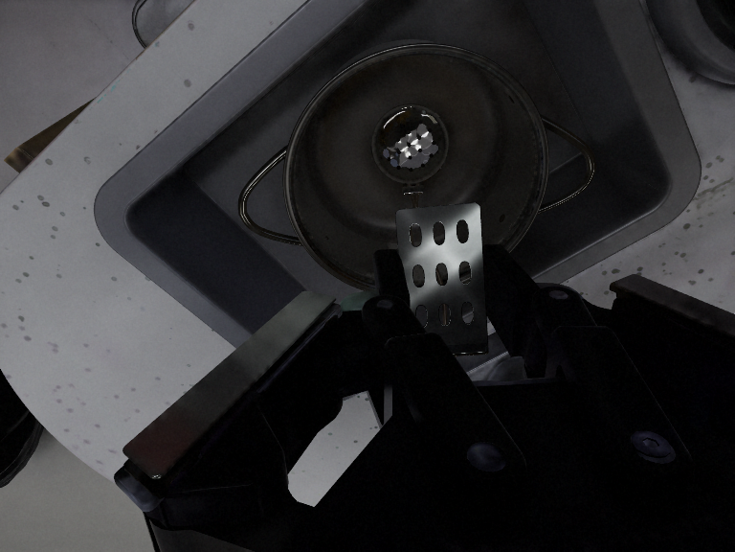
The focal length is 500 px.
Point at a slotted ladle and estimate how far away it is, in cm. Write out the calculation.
Position in the image: (420, 173)
Endpoints: (383, 115), (437, 173)
Size in the image = sqrt((437 - 383)**2 + (173 - 115)**2) = 79 px
Physical size ~ 4.4 cm
Depth = focal length * physical size / size in the image = 500 * 4.4 / 79 = 27.8 cm
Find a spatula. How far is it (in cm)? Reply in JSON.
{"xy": [426, 218], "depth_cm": 16.2}
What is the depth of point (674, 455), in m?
0.073
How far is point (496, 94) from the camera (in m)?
0.270
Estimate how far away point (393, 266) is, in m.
0.152
